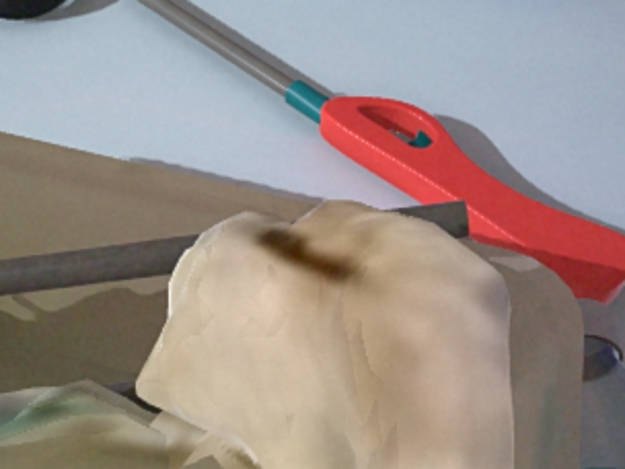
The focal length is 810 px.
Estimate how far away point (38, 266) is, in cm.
19.3
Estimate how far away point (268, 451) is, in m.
0.15
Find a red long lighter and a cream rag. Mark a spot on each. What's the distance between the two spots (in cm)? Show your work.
Red long lighter: at (595, 268), depth ≈ 30.4 cm
Cream rag: at (362, 467), depth ≈ 12.5 cm
Gap in the image plane ≈ 9.4 cm
Depth gap = 30.4 - 12.5 = 17.9 cm
Straight-line distance = √(gap in the image plane² + depth gap²) = √(9.4² + 17.9²) = 20.2 cm
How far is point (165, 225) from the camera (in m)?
0.22
